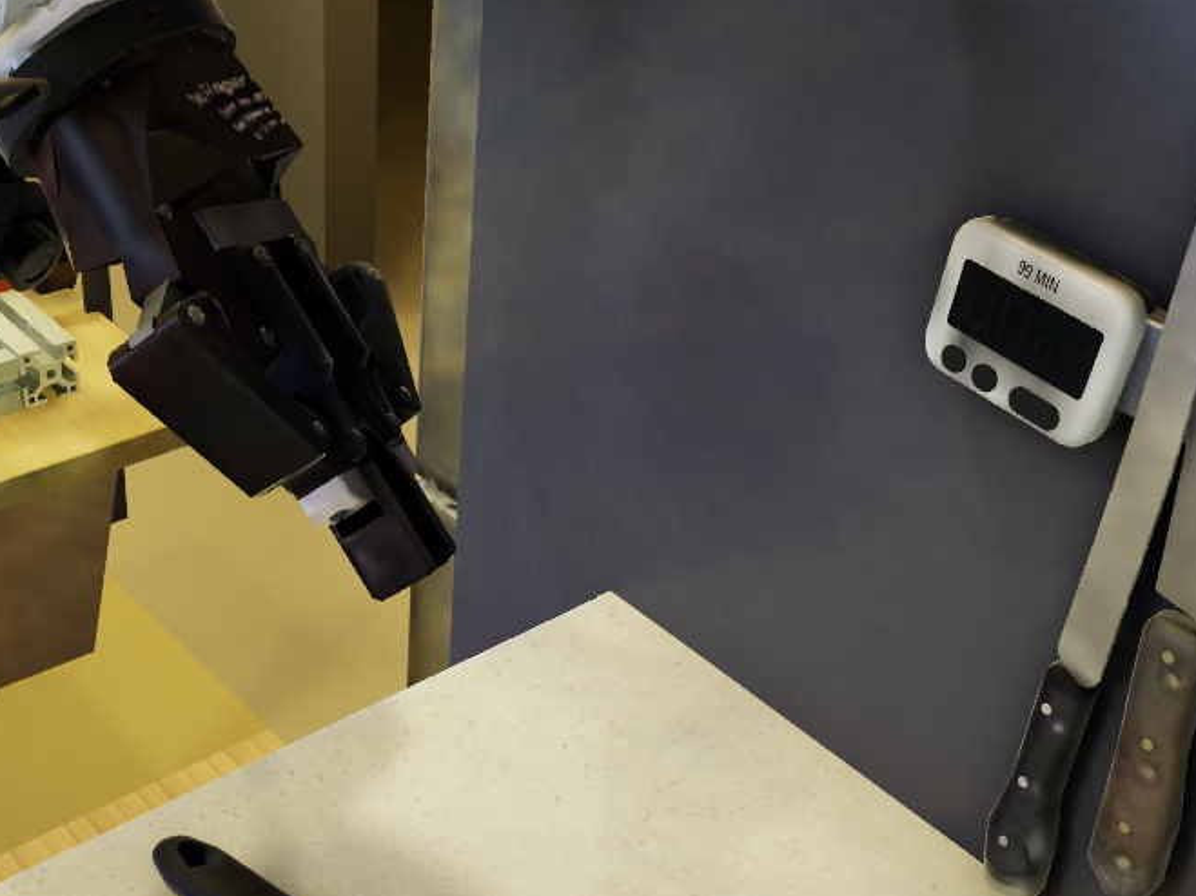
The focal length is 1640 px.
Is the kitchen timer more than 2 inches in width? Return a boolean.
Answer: true
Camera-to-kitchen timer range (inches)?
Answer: 23.3 inches
